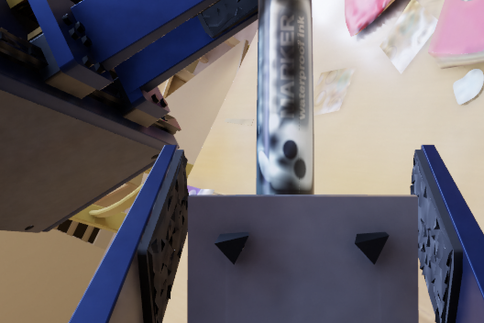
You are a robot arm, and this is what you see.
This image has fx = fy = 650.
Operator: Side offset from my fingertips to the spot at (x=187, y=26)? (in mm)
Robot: 46 millimetres left
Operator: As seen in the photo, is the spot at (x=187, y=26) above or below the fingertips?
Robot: above
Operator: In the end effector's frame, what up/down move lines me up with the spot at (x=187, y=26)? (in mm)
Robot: 23 millimetres up
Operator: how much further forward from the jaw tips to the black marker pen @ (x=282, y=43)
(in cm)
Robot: roughly 5.6 centimetres
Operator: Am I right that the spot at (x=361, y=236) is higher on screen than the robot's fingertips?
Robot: no
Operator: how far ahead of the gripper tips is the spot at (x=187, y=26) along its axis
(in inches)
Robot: roughly 3.7 inches
